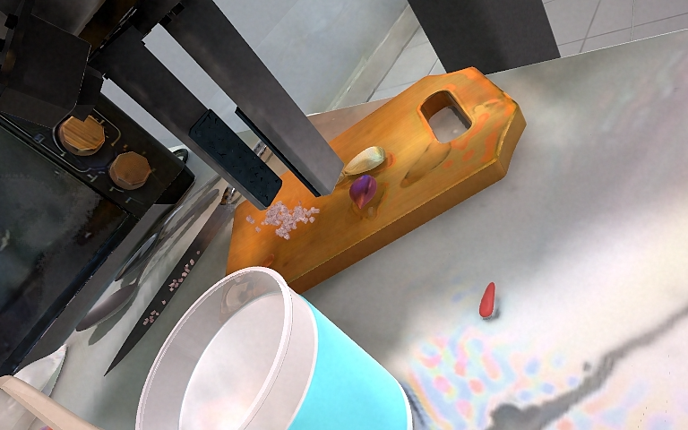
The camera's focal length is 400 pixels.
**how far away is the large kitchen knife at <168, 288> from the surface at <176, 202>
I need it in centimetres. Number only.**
18.8

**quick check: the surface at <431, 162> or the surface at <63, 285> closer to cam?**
surface at <431, 162>

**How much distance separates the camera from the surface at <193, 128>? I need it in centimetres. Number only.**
18.1

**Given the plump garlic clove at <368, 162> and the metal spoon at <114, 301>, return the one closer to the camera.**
plump garlic clove

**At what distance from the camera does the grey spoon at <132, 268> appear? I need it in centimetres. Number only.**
44.7

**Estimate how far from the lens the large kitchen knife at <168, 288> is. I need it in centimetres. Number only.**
37.5

